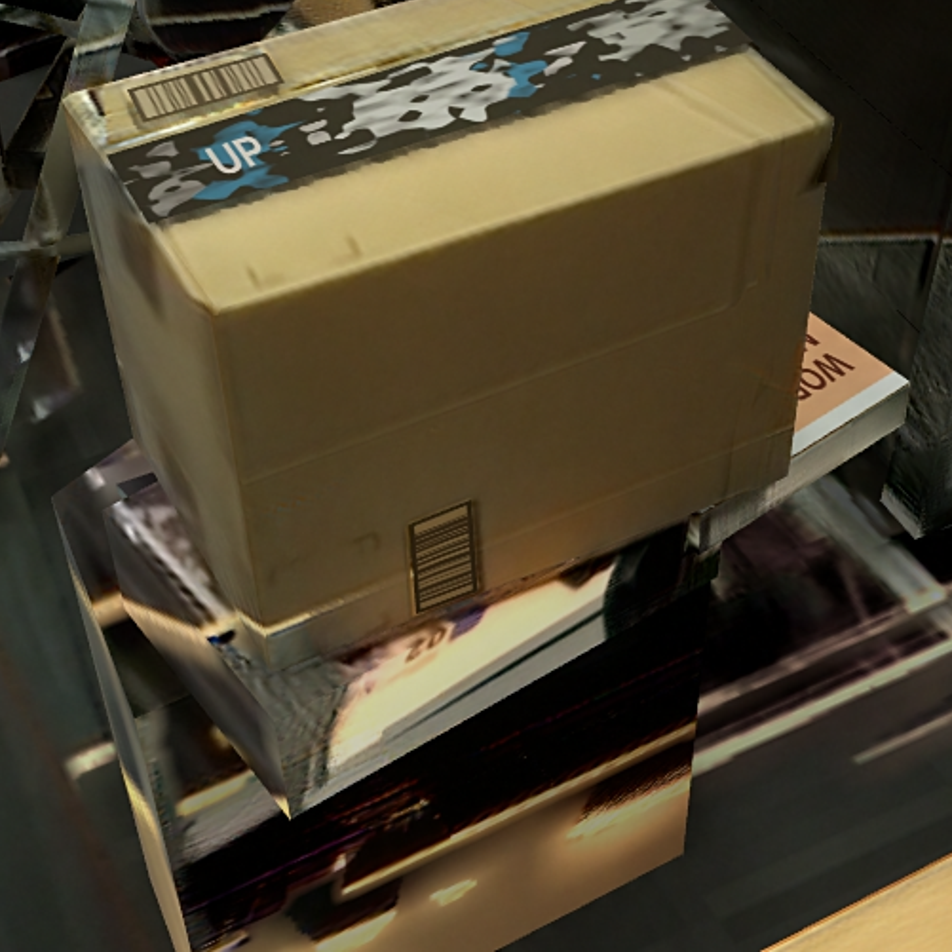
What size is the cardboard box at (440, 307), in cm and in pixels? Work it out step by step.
Actual span ≈ 39.1 cm
Endpoints: (125, 395), (822, 202)
Span in pixels = sqrt((822 - 125)^2 + (395 - 202)^2) = 723 px
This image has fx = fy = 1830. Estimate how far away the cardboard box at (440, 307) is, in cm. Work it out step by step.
Depth = focal length * actual span / span in pixels = 1830 * 39.1 / 723 = 99.0 cm
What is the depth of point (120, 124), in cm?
94.5
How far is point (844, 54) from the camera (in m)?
1.517
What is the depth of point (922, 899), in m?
0.515
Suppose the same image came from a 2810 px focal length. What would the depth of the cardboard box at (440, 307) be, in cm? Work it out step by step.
Depth = focal length * actual span / span in pixels = 2810 * 39.1 / 723 = 152.0 cm
